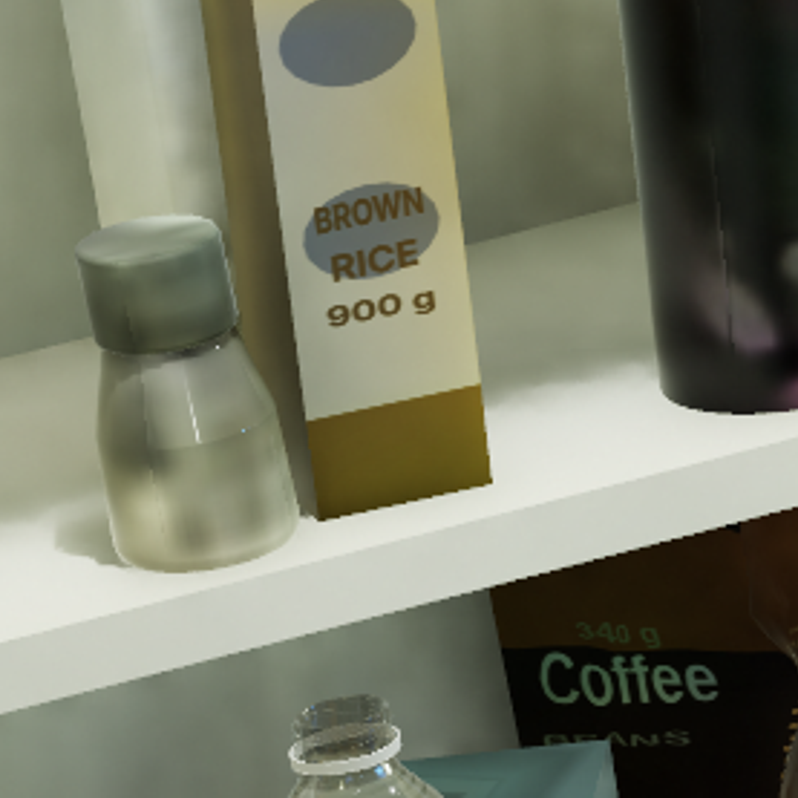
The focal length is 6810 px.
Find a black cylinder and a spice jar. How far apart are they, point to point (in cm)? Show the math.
Black cylinder: at (733, 56), depth ≈ 172.1 cm
Spice jar: at (165, 399), depth ≈ 168.6 cm
Gap in the image plane ≈ 16.6 cm
Depth gap = 172.1 − 168.6 = 3.5 cm
Total distance = √(gap in the image plane² + depth gap²) = √(16.6² + 3.5²) = 17.0 cm
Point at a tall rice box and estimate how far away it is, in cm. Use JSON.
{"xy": [352, 99], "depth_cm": 169.3}
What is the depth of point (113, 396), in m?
1.695
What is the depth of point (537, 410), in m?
1.783
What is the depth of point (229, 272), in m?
1.771
